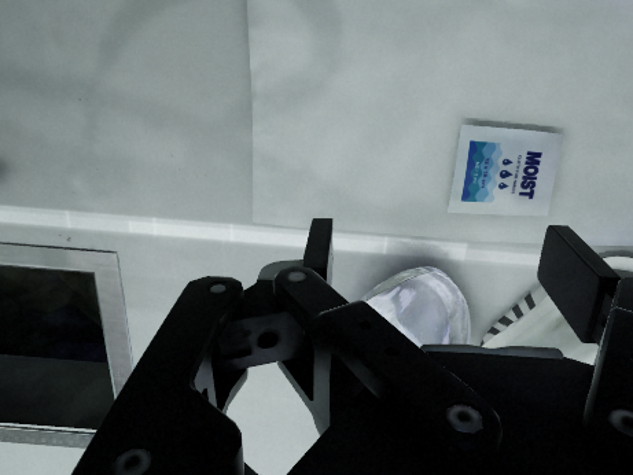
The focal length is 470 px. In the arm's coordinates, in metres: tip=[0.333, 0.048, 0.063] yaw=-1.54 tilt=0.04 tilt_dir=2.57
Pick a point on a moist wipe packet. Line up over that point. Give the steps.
Moist wipe packet: pixel (501, 158)
Where the gripper would land: (406, 151)
Gap right in the image: about 0.052 m
Gap up in the image: about -0.001 m
Image right, in the arm's axes = (cos(yaw), sin(yaw)) = (cos(-1.54), sin(-1.54)) = (0.031, -1.000)
Image up, in the arm's axes = (-sin(yaw), cos(yaw)) = (1.000, 0.031)
Move = gap right * image right + gap up * image up = 0.052 * (0.031, -1.000) + (-0.001) * (1.000, 0.031) = (0.001, -0.052) m
Target = tip + move = (0.333, 0.048) + (0.001, -0.052) = (0.334, -0.004) m
Distance to move = sqrt(0.001^2 + (-0.052)^2) = 0.052 m
Lined up before the move (within 0.02 m)? 0.052 >= 0.02, so no
